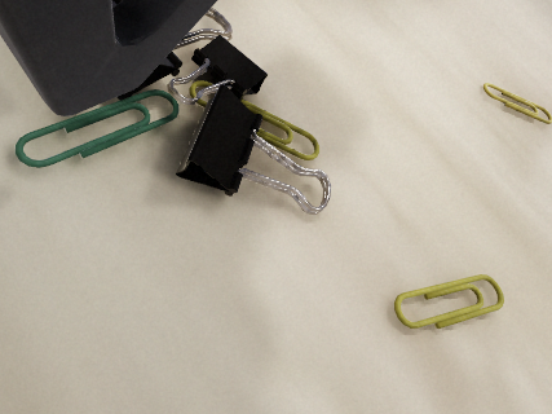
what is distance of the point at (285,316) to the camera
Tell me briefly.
Roughly 3.2 inches from the viewpoint.
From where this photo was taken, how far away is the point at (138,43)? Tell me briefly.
About 2.0 inches.
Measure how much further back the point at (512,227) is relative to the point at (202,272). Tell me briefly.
The point at (512,227) is farther by 1.9 inches.
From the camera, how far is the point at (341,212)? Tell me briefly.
I'd say 3.9 inches.
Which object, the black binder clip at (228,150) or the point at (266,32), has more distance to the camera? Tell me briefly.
The more distant is the point at (266,32).
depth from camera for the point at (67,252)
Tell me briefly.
Around 2.7 inches.
